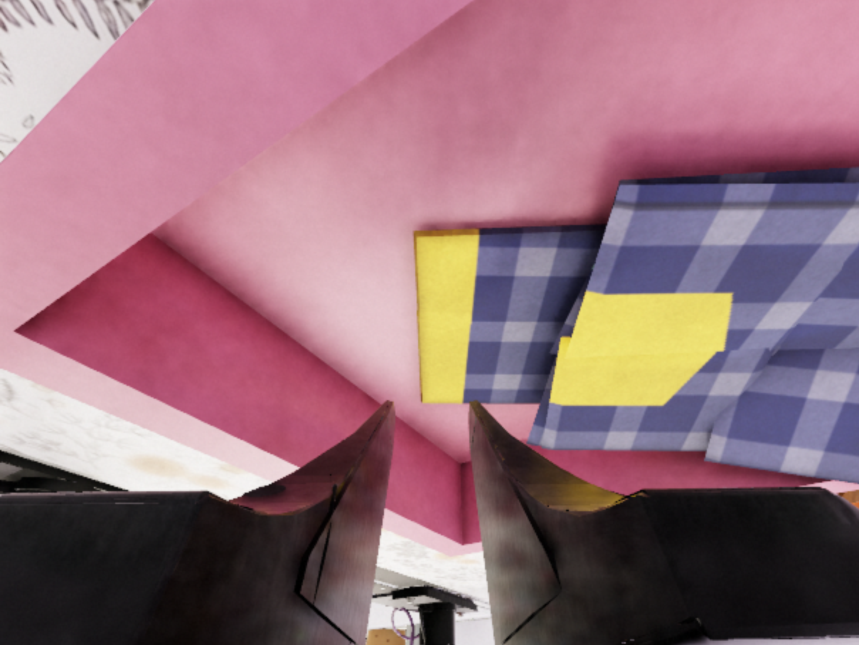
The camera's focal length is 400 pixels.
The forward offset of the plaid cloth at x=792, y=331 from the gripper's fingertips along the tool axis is 0.027 meters.
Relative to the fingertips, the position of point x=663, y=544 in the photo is lower.
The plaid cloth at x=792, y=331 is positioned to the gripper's right.
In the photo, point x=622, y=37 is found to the right of the gripper.
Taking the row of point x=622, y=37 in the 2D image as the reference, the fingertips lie below it.
